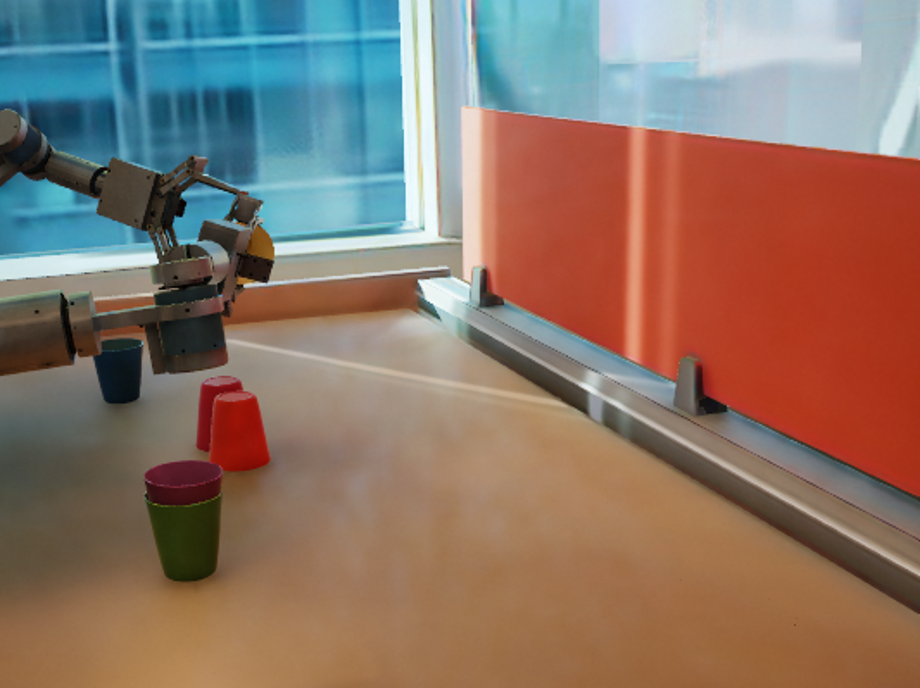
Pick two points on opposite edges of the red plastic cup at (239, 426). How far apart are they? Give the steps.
Real span: about 9.8 cm
Edges: (239, 391), (239, 470)
Span in pixels = 470 - 391 = 79 px
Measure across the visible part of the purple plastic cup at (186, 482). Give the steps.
Real span: about 7.2 cm
Edges: (146, 487), (222, 478)
Span in pixels = sqrt((222 - 146)^2 + (487 - 478)^2) = 77 px
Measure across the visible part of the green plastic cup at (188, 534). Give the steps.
Real span: about 6.4 cm
Edges: (153, 537), (220, 533)
Span in pixels = sqrt((220 - 153)^2 + (537 - 533)^2) = 67 px
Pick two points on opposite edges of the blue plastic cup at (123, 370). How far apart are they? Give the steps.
Real span: about 6.4 cm
Edges: (97, 370), (141, 370)
Span in pixels = 141 - 97 = 44 px
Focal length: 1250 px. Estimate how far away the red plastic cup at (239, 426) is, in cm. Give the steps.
Distance = focal length * real span / span in pixels = 1250 * 9.8 / 79 = 155.1 cm
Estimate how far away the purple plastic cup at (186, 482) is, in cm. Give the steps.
Distance = focal length * real span / span in pixels = 1250 * 7.2 / 77 = 116.9 cm
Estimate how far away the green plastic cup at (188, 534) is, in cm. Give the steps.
Distance = focal length * real span / span in pixels = 1250 * 6.4 / 67 = 119.4 cm
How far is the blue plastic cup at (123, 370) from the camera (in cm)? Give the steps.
Distance = focal length * real span / span in pixels = 1250 * 6.4 / 44 = 181.8 cm
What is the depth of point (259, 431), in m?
1.546
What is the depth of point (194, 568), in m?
1.219
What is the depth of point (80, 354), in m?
1.153
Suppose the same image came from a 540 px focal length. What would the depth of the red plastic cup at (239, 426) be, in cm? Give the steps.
Distance = focal length * real span / span in pixels = 540 * 9.8 / 79 = 67.0 cm
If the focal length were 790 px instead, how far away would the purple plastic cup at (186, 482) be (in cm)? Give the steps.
Distance = focal length * real span / span in pixels = 790 * 7.2 / 77 = 73.9 cm
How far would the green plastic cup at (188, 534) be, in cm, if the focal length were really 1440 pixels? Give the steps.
Distance = focal length * real span / span in pixels = 1440 * 6.4 / 67 = 137.6 cm
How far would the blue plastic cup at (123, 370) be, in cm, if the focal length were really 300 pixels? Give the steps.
Distance = focal length * real span / span in pixels = 300 * 6.4 / 44 = 43.6 cm
